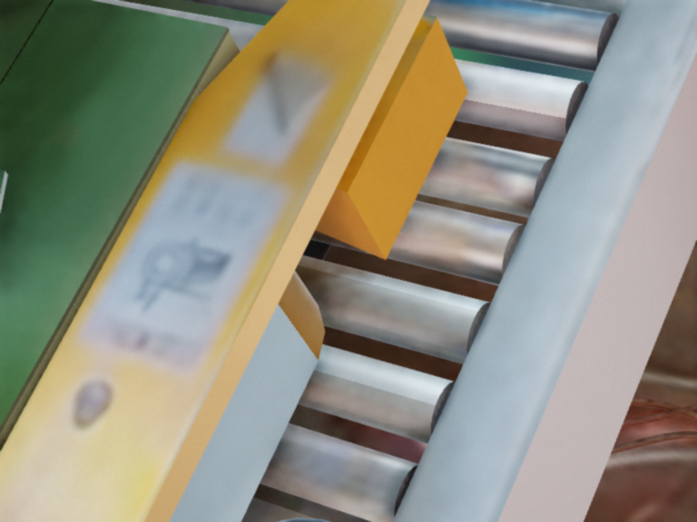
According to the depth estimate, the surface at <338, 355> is 26.0 in from the camera.
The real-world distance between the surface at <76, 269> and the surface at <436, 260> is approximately 6.4 in.
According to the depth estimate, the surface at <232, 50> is 25.7 in from the camera.
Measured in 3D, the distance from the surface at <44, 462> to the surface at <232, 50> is 7.6 in.
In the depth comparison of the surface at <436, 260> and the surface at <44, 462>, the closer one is the surface at <44, 462>.
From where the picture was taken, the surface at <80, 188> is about 24.7 in away.
